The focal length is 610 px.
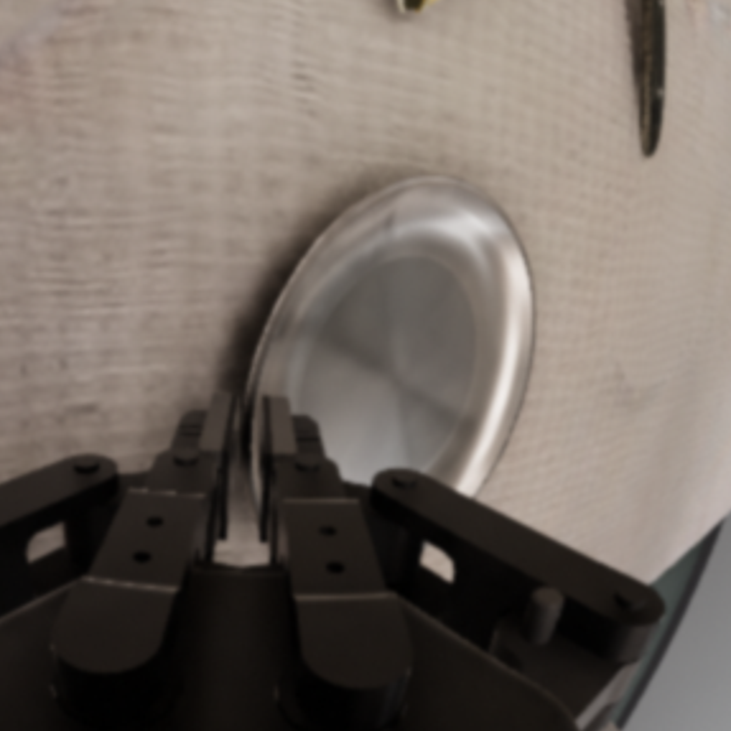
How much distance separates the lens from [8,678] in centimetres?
5.5

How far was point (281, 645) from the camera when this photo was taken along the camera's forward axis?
71 millimetres

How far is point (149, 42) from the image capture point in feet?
0.430

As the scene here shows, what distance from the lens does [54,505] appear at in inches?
3.57

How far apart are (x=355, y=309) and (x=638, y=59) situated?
0.215 meters

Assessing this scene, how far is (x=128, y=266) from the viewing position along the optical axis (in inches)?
5.76

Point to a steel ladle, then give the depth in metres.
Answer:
[655, 54], 0.253 metres

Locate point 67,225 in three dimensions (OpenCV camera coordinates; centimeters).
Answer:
(-7.2, -3.4, 13.3)

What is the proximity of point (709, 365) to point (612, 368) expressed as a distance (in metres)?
0.174

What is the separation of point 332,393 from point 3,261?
103mm

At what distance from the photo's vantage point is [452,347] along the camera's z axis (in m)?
0.225

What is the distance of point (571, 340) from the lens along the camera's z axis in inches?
11.14

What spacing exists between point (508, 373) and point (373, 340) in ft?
0.255

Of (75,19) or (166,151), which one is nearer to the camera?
(75,19)

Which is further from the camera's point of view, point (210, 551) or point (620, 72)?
point (620, 72)

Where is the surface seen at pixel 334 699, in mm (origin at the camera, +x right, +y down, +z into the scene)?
(-2, 34, 56)

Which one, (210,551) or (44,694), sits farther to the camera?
(210,551)

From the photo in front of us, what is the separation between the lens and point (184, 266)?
156mm
